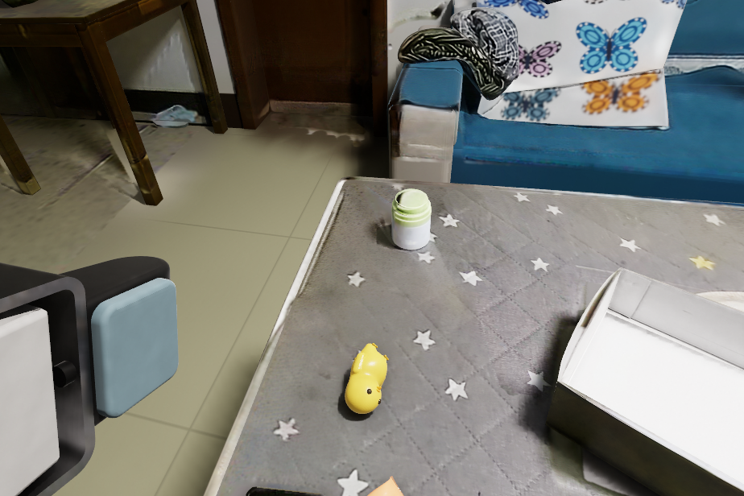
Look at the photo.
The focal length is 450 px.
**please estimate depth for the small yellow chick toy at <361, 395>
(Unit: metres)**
Around 0.446 m.

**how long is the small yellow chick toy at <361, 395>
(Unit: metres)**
Around 0.073 m.

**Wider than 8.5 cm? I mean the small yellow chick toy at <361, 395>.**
Nope.

